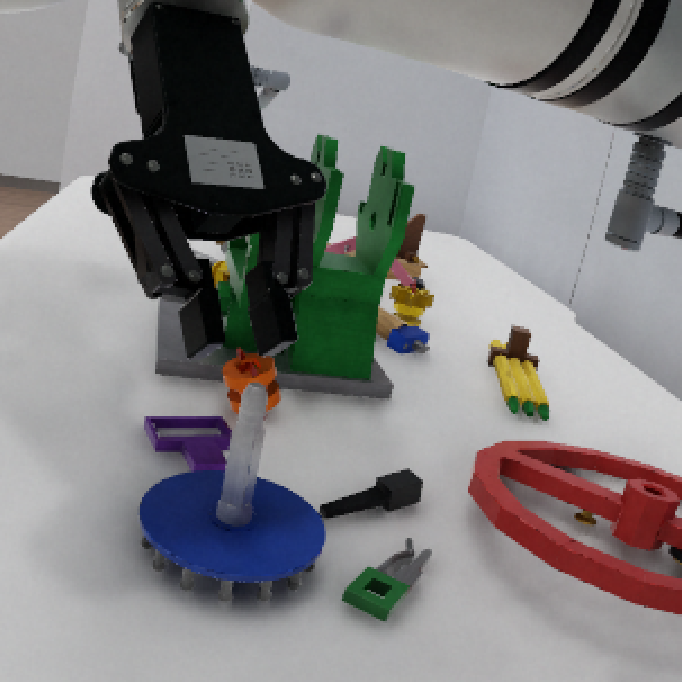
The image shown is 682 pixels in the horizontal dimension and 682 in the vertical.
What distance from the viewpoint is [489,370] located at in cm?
54.8

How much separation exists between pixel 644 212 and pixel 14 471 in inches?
10.03

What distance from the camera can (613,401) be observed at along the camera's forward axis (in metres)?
0.536

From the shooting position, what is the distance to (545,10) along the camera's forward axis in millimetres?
126

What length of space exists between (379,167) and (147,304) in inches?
7.89

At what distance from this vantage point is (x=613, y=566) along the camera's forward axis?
254mm

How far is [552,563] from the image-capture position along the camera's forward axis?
26.5 cm

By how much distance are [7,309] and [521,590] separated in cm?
36.2

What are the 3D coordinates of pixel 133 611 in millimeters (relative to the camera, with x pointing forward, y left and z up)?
(226, 67, -90)

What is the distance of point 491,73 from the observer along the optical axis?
144mm

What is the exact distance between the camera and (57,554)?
0.243 m

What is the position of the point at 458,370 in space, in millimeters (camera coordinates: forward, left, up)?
(533, -85, -21)

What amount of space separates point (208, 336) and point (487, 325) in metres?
0.467

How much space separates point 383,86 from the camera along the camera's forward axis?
1108 mm
